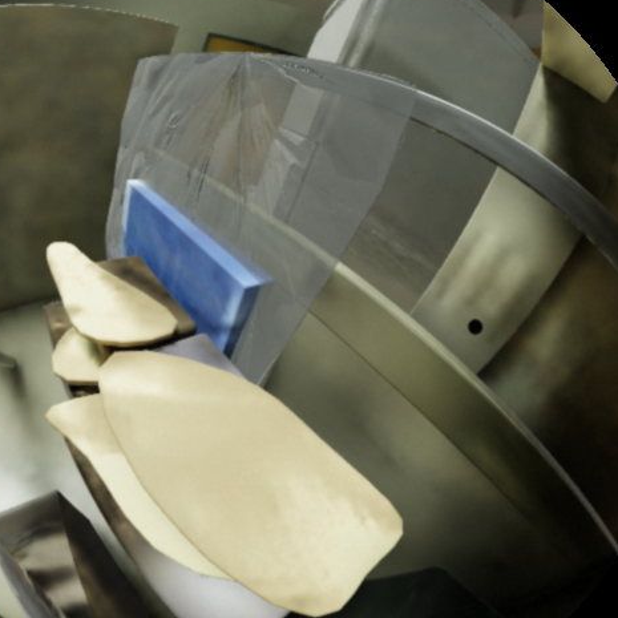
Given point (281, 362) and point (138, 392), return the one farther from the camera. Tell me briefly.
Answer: That's point (281, 362).
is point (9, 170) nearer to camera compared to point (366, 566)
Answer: no
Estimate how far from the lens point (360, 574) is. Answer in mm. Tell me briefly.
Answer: It's roughly 70 mm from the lens.
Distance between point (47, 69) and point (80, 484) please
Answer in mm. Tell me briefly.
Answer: Roughly 315 mm in a straight line.
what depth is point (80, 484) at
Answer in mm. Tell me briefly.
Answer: Its depth is about 129 mm.
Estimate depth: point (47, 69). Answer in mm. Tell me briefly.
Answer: I'd estimate 104 mm.
